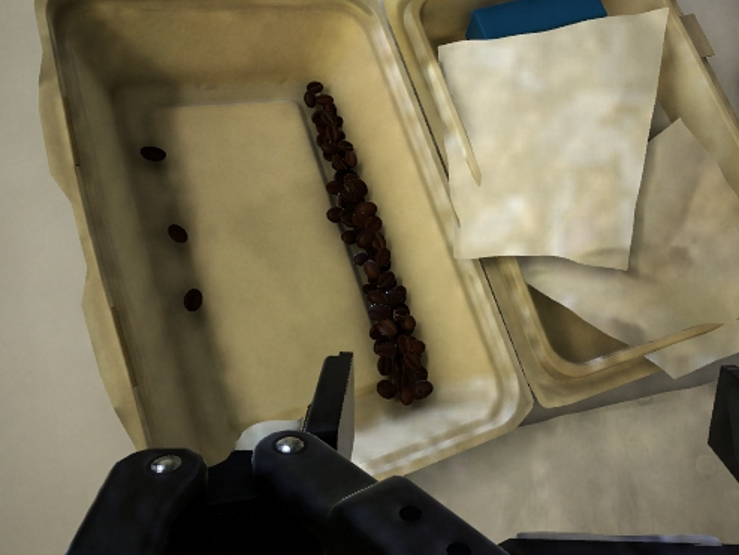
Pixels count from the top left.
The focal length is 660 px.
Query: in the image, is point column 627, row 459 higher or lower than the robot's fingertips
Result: lower
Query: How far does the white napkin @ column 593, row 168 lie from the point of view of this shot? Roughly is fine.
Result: about 31 cm
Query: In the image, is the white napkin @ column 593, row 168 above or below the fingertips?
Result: above
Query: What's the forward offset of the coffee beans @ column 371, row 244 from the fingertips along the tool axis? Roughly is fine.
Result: about 17 cm
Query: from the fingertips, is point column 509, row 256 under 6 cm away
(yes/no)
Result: no
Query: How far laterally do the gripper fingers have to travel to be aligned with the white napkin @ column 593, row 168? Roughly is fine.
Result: 6 cm right
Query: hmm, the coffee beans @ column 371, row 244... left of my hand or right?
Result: left
